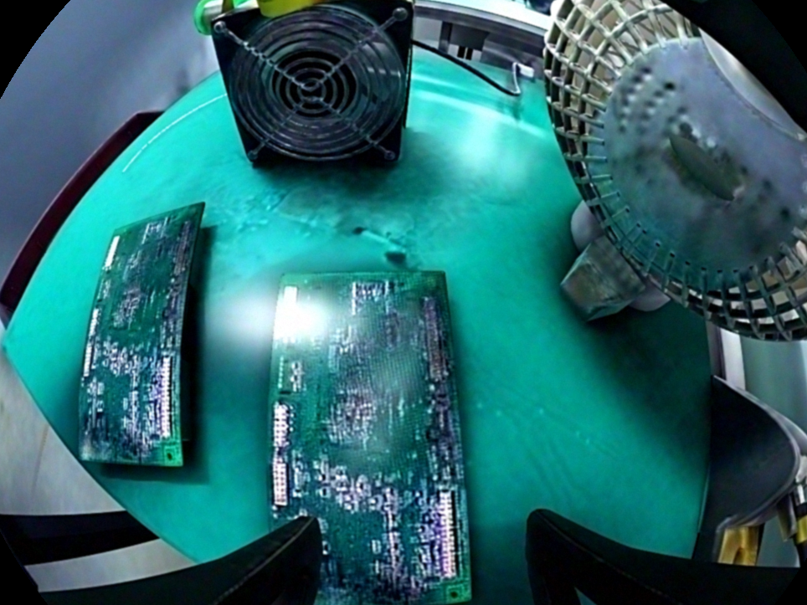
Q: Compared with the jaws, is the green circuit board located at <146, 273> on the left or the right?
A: left
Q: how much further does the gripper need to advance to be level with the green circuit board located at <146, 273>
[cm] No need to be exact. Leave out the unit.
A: 9
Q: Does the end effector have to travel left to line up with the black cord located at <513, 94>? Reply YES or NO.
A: NO.
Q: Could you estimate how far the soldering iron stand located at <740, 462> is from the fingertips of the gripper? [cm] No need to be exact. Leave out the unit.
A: 21
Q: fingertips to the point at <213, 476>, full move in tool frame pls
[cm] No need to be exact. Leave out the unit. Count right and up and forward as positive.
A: -10, -3, 5
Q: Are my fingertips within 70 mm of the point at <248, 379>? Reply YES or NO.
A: NO.
